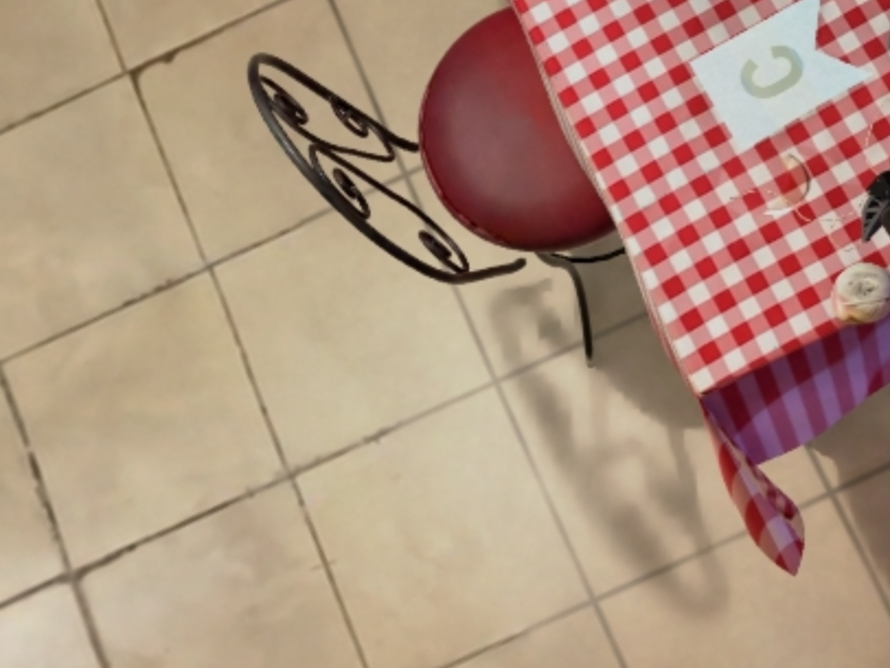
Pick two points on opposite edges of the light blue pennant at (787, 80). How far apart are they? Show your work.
Real span: about 11.0 cm
Opposite edges: (755, 26), (806, 112)
Span in pixels = sqrt((806 - 755)^2 + (112 - 26)^2) = 100 px
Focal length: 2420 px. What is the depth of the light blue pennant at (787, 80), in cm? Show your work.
Distance from the camera = focal length * real span / span in pixels = 2420 * 11.0 / 100 = 266.2 cm
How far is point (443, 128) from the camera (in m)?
2.878
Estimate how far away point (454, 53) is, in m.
2.903
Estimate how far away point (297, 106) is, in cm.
267.6
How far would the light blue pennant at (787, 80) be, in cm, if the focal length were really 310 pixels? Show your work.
Distance from the camera = focal length * real span / span in pixels = 310 * 11.0 / 100 = 34.1 cm
